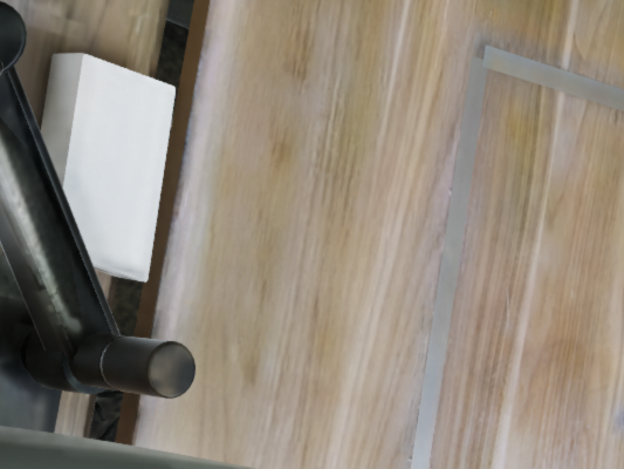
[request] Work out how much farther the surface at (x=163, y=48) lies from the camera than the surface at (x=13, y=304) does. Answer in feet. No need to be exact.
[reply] 3
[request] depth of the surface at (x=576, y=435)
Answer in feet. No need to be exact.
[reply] 5
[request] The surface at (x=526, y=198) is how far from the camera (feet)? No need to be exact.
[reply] 5
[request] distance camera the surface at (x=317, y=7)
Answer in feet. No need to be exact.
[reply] 4
